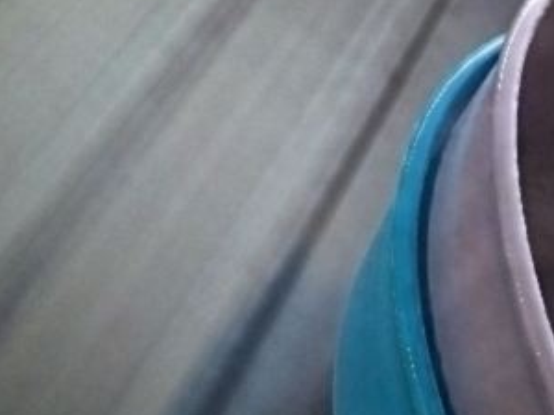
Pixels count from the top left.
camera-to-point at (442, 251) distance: 14 cm.
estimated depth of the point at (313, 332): 18 cm.
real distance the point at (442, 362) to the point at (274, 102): 8 cm.
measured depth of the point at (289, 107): 21 cm.
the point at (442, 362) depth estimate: 14 cm.
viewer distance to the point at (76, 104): 18 cm.
